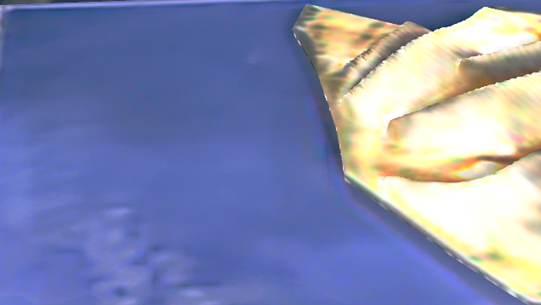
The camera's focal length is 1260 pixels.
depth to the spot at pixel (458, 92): 0.53 m
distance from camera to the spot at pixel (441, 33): 0.55 m
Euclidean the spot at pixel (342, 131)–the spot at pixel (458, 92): 0.05 m
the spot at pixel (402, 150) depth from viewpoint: 0.50 m
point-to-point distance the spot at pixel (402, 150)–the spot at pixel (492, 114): 0.04 m
